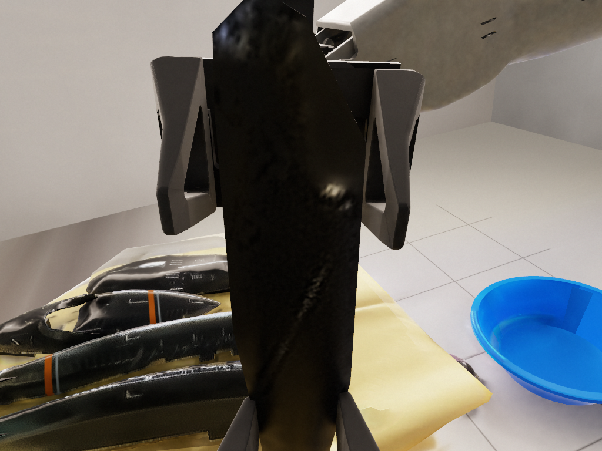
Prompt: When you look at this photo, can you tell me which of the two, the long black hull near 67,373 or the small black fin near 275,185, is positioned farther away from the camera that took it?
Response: long black hull

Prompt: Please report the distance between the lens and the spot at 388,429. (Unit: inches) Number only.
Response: 13.8

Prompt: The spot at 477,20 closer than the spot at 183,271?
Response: yep

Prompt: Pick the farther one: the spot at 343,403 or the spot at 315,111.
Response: spot at 343,403

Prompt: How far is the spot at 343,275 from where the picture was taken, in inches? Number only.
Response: 3.3

